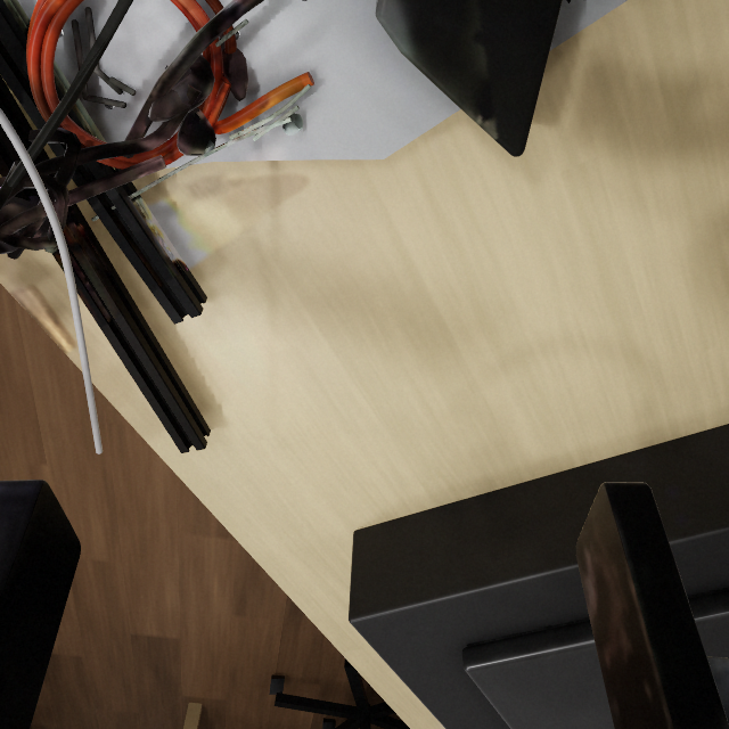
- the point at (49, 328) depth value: 19in
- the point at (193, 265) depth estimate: 18in
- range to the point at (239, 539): 25in
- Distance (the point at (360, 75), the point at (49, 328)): 11in
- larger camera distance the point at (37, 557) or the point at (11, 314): the point at (11, 314)
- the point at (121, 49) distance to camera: 14in
